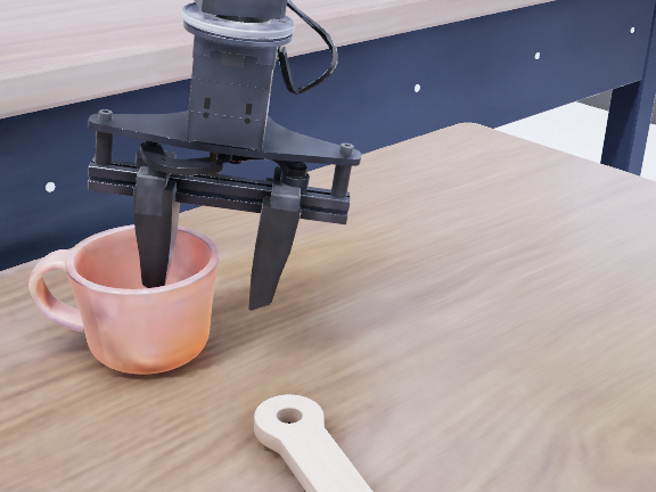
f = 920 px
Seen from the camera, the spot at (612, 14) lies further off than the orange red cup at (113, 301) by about 728 millimeters.
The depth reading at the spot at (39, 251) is 655 millimeters.
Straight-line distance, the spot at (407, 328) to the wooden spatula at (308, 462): 110 millimeters.
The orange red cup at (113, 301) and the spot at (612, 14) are 883 millimeters apart.
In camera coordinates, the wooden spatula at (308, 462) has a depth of 302 millimeters.
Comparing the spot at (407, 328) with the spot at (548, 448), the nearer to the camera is the spot at (548, 448).
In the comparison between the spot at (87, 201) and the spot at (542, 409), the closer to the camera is the spot at (542, 409).
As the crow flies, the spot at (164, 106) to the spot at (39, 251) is 141 millimeters.
